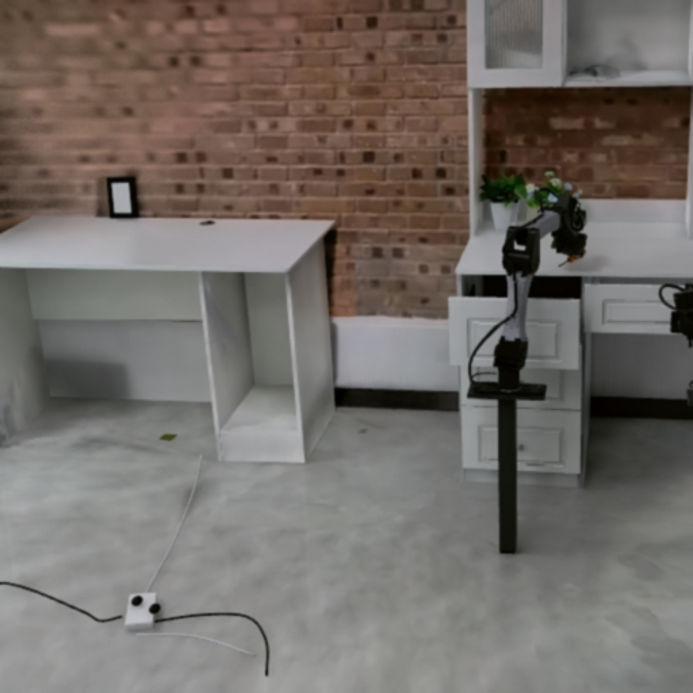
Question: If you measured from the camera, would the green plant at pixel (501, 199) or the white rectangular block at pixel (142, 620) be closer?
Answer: The white rectangular block.

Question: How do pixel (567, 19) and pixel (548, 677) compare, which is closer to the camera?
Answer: The closer one is pixel (548, 677).

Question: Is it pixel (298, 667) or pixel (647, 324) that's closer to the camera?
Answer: Going with pixel (298, 667).

